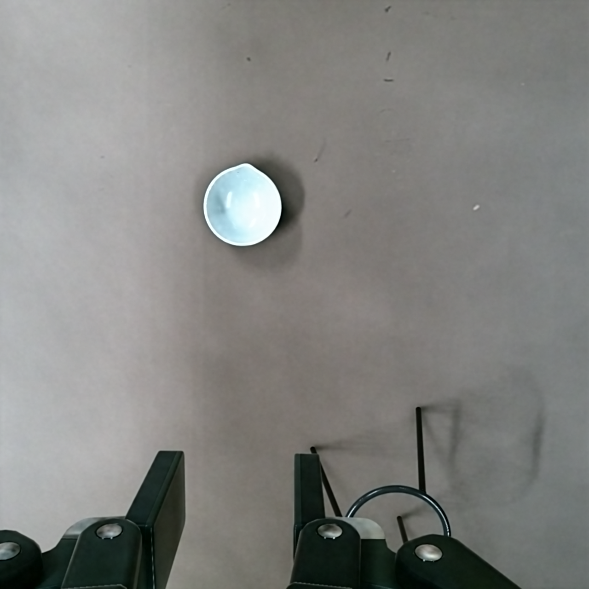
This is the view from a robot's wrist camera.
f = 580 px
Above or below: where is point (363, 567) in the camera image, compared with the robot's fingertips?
below
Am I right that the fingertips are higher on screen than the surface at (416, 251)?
no
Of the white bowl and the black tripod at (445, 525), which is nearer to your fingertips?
black tripod
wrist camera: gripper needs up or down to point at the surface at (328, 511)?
down
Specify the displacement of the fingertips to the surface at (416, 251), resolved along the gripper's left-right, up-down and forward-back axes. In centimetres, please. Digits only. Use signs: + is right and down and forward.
[12.8, -3.4, 37.2]
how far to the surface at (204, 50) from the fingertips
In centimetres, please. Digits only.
43.5
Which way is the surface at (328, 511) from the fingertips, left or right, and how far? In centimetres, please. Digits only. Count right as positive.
5.2
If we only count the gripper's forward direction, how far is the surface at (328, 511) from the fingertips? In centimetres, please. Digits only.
38.5
